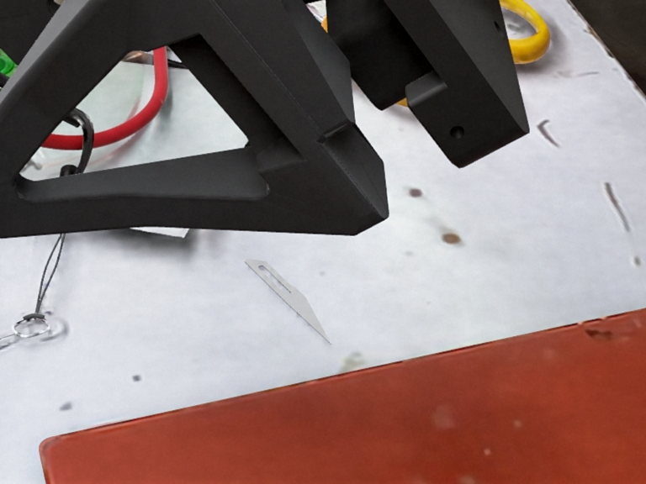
What's the depth of the thin metal blade at 300,304 in this frame, in centimetres? Answer in JSON.
=> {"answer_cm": 41.8}
Checking: how far is the point at 148,235 from the red cable at 125,130, in centimetres? Answer in JSON.
=> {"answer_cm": 3.4}
How far away does the red cable at 125,130 sit from the point where this was shot, in centimetres? Answer in JSON.
=> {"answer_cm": 45.2}
Need depth of the point at 261,142 from the camera. Give it in centimetres. Answer in JSON.
=> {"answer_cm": 26.0}
What is the depth value of the point at 613,466, in centimetres? Answer in JSON.
=> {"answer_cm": 37.3}
